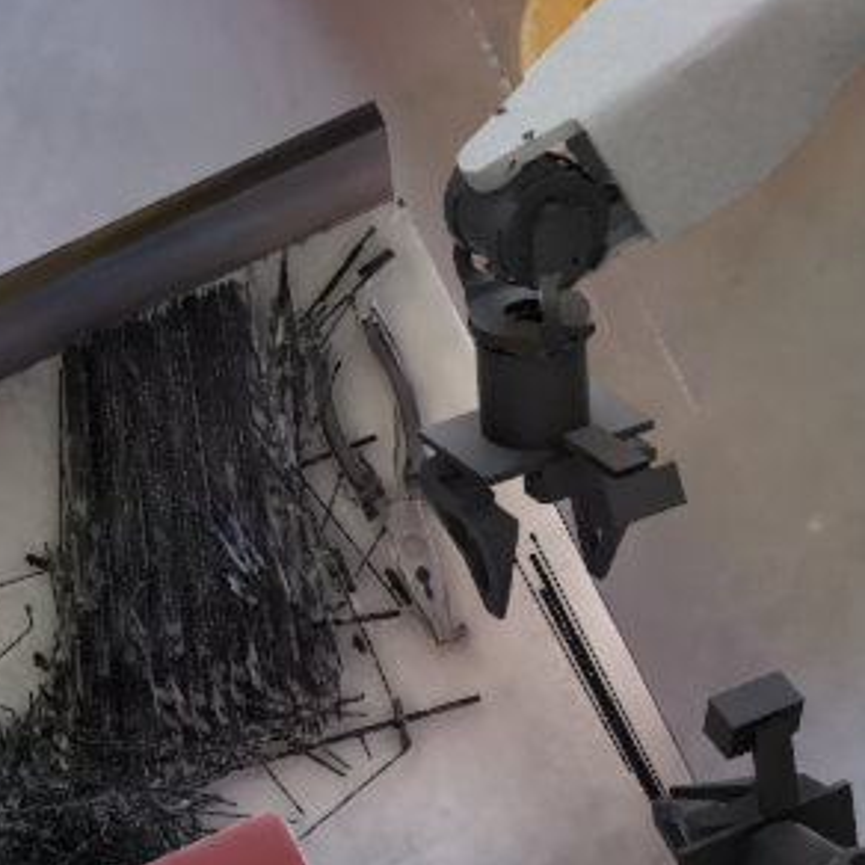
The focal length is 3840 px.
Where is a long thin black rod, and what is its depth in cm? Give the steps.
Location: (111, 416)
Edge pixels: (105, 352), (130, 589)
Apparent size = sqrt((130 - 105)**2 + (589 - 352)**2) = 238 px
True size ~ 13.6 cm
Depth = focal length * true size / apparent size = 3840 * 13.6 / 238 = 219.4 cm
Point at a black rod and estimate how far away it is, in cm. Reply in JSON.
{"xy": [656, 792], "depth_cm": 199.9}
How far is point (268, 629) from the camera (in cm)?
209.6
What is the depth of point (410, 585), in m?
2.10
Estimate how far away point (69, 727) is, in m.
2.08
